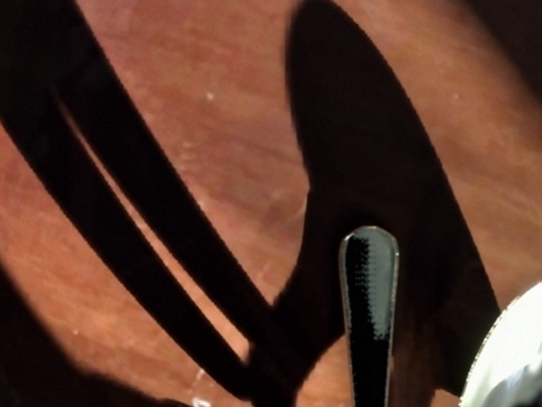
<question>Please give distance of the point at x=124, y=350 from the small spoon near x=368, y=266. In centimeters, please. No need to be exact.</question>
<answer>around 7 cm</answer>
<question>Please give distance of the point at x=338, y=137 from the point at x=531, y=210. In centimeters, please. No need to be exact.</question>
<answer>around 5 cm</answer>
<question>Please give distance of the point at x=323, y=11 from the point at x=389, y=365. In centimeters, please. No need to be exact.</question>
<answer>around 9 cm</answer>
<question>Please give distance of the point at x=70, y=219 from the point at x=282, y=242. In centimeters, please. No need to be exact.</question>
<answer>around 5 cm</answer>
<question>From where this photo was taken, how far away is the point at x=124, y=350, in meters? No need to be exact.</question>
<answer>around 0.12 m</answer>
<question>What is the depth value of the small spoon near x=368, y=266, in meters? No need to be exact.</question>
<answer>around 0.11 m</answer>
